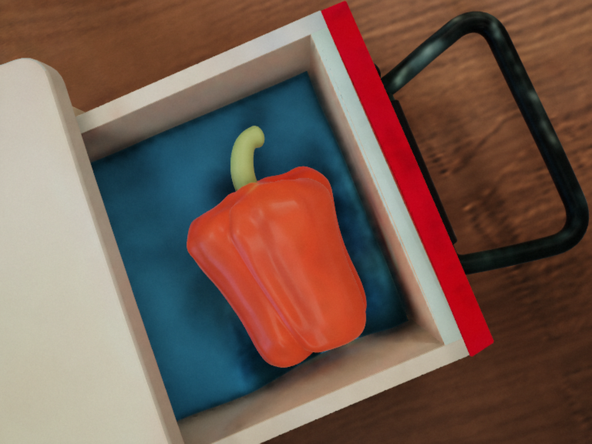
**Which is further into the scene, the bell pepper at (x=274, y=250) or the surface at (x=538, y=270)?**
the surface at (x=538, y=270)

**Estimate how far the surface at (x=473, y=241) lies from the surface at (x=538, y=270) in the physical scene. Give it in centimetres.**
~3.3 cm

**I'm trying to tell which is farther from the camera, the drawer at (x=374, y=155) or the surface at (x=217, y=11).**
the surface at (x=217, y=11)

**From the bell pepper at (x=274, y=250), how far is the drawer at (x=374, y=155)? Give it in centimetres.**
~4.2 cm

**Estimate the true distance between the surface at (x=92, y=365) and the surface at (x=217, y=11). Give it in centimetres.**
~17.4 cm

